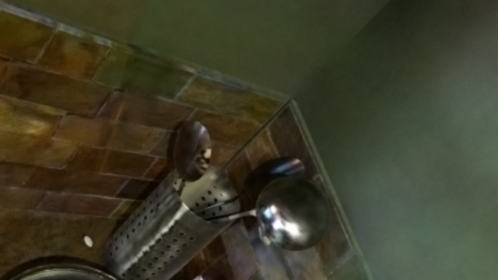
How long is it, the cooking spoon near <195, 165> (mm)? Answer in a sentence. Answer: The length of the cooking spoon near <195, 165> is about 73 mm.
